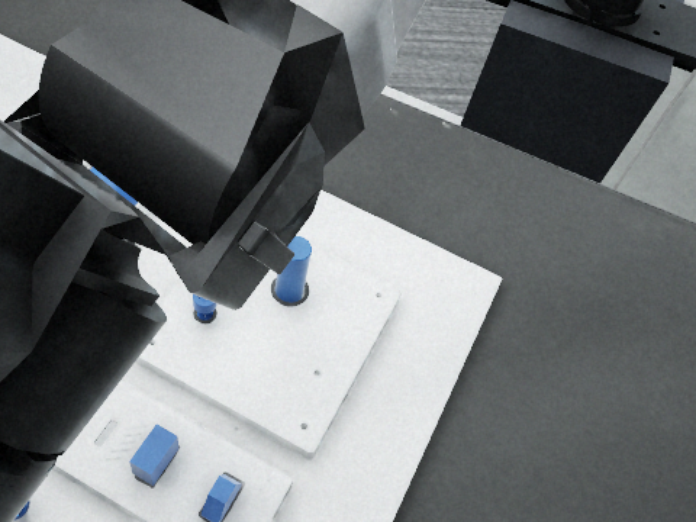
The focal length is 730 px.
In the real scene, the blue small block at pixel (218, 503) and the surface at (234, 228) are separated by 7.1 inches, point to point.
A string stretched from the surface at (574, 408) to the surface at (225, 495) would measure 8.0 inches.
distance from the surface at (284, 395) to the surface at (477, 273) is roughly 5.8 inches
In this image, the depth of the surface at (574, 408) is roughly 16.1 inches.
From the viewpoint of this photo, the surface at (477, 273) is 17.5 inches away.
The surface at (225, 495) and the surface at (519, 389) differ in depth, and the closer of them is the surface at (225, 495).
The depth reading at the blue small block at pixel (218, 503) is 12.6 inches.
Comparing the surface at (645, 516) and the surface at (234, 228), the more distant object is the surface at (645, 516).
